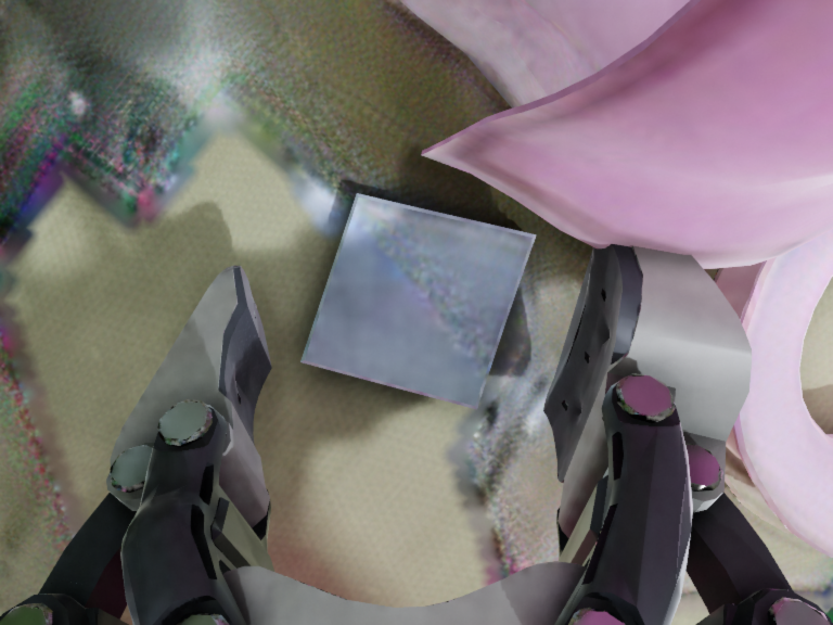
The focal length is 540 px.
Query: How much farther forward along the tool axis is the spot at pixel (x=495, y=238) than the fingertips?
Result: 15 mm.
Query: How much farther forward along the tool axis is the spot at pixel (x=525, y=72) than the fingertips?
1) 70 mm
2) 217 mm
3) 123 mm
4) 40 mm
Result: 4) 40 mm
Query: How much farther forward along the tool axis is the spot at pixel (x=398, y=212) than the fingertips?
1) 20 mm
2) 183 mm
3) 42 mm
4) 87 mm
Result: 1) 20 mm
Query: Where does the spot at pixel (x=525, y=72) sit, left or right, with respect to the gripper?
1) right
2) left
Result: 1) right
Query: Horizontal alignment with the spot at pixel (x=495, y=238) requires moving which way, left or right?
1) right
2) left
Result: 1) right
